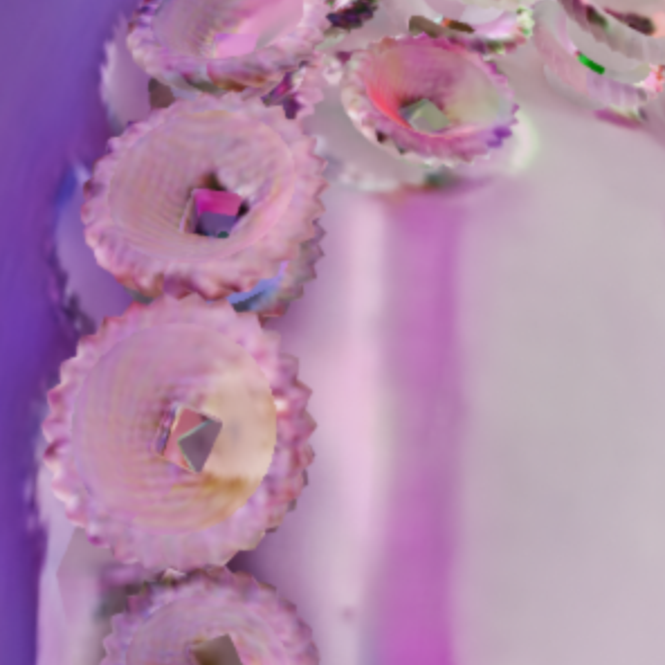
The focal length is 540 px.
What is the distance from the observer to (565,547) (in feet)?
0.520

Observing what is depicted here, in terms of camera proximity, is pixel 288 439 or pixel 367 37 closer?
pixel 288 439

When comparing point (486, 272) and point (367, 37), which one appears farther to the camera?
point (367, 37)

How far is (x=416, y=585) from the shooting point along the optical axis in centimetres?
15.2

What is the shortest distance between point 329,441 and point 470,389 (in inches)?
1.94

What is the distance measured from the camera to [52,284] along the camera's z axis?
13.6 cm

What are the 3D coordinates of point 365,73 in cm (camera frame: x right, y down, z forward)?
(1.2, -9.2, 17.8)

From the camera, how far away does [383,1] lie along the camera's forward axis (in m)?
0.197

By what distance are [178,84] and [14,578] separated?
14.4 centimetres

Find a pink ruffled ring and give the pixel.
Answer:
(221, 147)

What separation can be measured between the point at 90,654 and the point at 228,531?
66 millimetres

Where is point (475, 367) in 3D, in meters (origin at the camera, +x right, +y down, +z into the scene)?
(0.047, 0.010, 0.175)

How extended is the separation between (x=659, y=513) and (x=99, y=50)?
0.785ft

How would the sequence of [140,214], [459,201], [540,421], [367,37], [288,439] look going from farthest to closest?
[367,37] → [459,201] → [540,421] → [140,214] → [288,439]

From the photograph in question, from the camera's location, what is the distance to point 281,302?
0.151 meters

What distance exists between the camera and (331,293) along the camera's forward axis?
177 millimetres

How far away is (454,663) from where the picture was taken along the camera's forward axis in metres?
0.145

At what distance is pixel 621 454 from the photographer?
169mm
